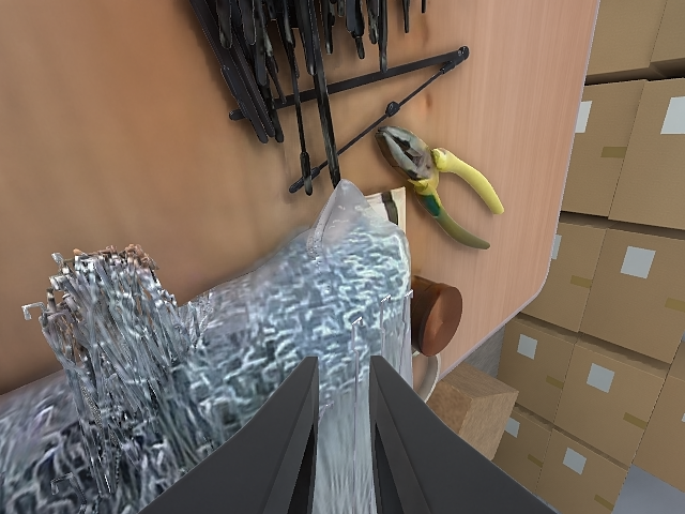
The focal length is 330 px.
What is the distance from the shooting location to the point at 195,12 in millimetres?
128

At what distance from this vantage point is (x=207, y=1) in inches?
5.09

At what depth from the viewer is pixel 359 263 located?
0.14 metres

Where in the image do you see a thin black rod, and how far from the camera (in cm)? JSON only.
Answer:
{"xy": [379, 28], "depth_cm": 15.6}

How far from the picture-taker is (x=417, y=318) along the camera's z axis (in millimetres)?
240

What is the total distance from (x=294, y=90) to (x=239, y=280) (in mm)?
96

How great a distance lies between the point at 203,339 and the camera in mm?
108

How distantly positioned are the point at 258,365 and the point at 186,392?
0.071ft

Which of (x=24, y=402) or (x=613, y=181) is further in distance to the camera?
(x=613, y=181)

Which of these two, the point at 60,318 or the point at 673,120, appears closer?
the point at 60,318

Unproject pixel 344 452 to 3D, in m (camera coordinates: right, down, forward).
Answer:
(0.001, 0.082, 0.137)

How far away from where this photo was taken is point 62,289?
0.08 m

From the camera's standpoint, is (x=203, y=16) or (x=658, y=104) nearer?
(x=203, y=16)

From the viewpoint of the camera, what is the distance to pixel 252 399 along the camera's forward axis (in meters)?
0.10

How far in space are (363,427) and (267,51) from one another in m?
0.17

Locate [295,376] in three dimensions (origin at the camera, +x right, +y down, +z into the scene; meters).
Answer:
(-0.009, 0.024, 0.065)

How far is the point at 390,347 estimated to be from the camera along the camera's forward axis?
0.14 metres

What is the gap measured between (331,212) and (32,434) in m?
0.14

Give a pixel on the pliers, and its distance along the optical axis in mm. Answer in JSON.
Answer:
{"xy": [424, 187], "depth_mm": 242}
